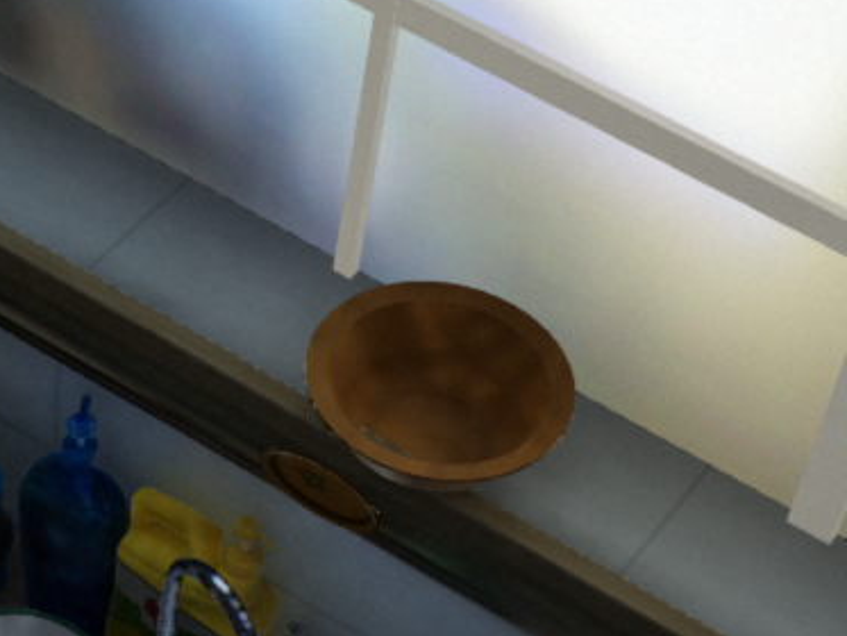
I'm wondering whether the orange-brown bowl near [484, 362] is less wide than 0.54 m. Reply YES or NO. YES.
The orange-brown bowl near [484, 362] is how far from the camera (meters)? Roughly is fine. 2.6 m.
